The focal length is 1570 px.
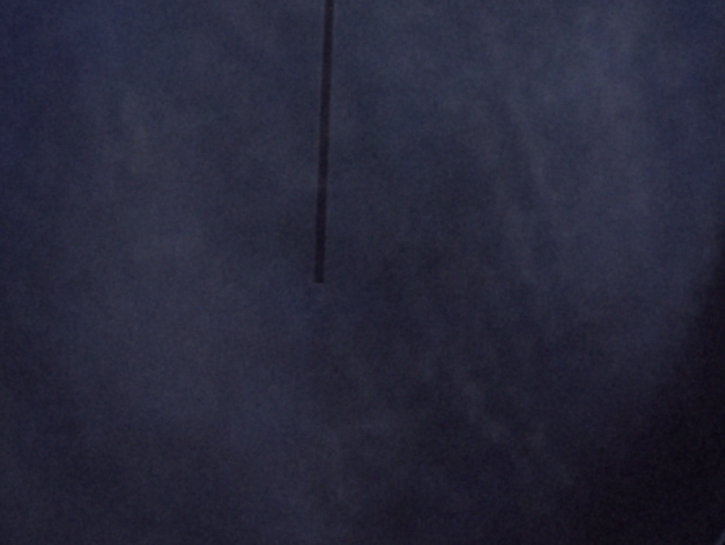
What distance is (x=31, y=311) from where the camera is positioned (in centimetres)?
10.3

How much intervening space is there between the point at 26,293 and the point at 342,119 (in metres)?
0.023

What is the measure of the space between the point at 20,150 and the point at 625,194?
4.1 cm

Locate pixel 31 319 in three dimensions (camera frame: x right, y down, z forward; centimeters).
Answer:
(-2.1, 0.3, 10.2)

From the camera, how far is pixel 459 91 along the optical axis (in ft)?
0.338

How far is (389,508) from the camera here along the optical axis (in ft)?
0.313

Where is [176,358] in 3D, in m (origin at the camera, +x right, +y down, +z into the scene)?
(-0.011, 0.005, 0.099)

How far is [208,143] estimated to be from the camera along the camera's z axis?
102mm

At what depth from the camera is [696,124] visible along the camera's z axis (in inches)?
4.22

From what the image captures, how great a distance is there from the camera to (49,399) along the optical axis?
10.1 cm

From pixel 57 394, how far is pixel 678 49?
48 mm

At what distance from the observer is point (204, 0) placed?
10.6 centimetres

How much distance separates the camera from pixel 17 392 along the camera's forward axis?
0.102 meters
